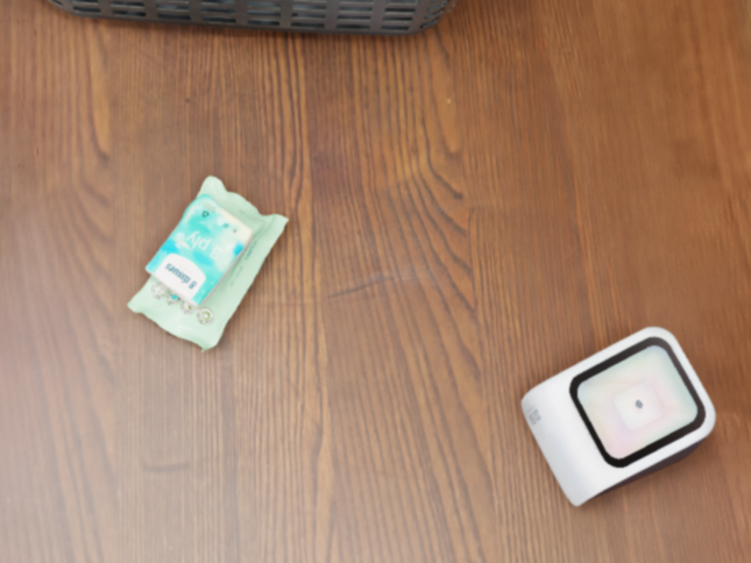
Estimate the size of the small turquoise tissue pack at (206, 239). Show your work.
Physical size ≈ 7.5 cm
Edges: (169, 289), (228, 212)
Size in pixels = √((228 - 169)² + (289 - 212)²) = 97 px
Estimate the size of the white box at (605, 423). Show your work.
Physical size ≈ 13.4 cm
Edges: (544, 456), (697, 375)
Size in pixels = √((697 - 544)² + (456 - 375)²) = 173 px
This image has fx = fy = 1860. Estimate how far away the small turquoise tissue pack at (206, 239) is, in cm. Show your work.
Distance from the camera = focal length · physical size / size in pixels = 1860 · 7.5 / 97 = 143.8 cm
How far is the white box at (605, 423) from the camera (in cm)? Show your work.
Distance from the camera = focal length · physical size / size in pixels = 1860 · 13.4 / 173 = 144.1 cm
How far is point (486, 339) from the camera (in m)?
1.449
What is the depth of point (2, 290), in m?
1.465
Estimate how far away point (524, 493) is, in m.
1.403
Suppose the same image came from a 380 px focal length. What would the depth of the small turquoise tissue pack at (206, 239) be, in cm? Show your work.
Distance from the camera = focal length · physical size / size in pixels = 380 · 7.5 / 97 = 29.4 cm
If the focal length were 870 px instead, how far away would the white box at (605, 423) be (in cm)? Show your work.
Distance from the camera = focal length · physical size / size in pixels = 870 · 13.4 / 173 = 67.4 cm
